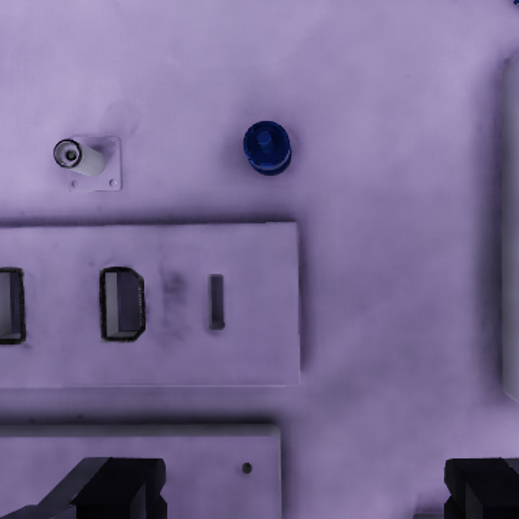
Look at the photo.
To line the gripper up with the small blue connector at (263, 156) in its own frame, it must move 2.9 inches up.
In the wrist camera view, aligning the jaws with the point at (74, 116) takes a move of 2.9 inches to the left and 3.5 inches up.
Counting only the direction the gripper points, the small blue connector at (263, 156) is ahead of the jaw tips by 1.8 inches.
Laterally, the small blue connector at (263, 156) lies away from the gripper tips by 0.5 inches to the left.
